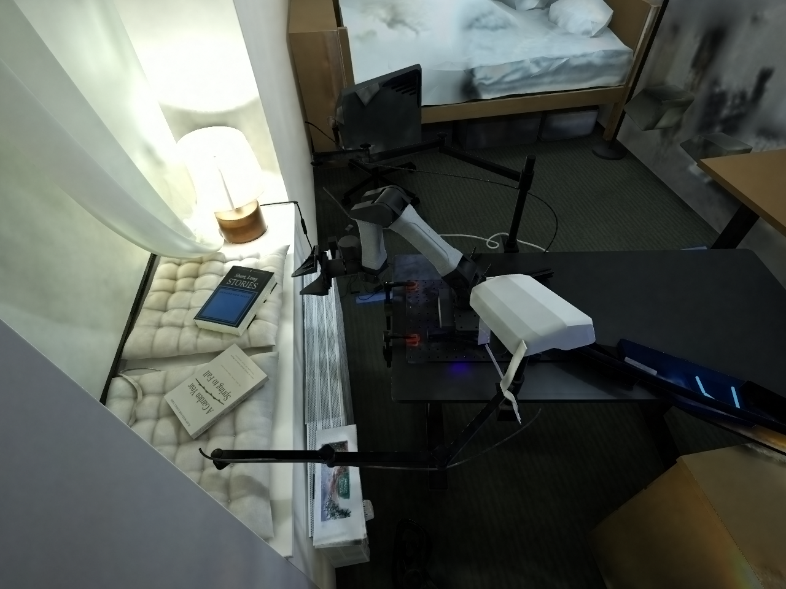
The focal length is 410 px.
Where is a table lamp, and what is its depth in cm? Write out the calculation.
Pixel: (217, 151)
Opposite edges: (210, 127), (247, 242)
Apparent span = √((247 - 210)² + (242 - 127)²) = 121 px
Real span ≈ 39.4 cm
Depth = focal length · real span / apparent span = 410 · 39.4 / 121 = 133.5 cm
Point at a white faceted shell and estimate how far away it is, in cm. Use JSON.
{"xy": [518, 309], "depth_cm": 74.5}
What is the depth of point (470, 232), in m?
2.646
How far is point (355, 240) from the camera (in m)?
1.200
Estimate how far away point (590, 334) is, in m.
0.736
